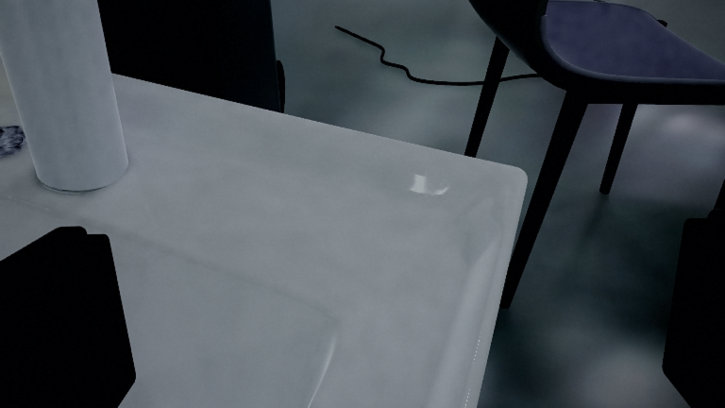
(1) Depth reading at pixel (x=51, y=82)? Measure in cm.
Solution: 28.7 cm.
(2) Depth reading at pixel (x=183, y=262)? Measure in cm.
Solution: 29.4 cm.
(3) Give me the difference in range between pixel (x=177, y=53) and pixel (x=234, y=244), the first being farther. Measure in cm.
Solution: 42.5 cm.
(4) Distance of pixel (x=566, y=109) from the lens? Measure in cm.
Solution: 75.4 cm.
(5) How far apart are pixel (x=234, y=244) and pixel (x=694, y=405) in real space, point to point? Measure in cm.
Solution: 25.5 cm.
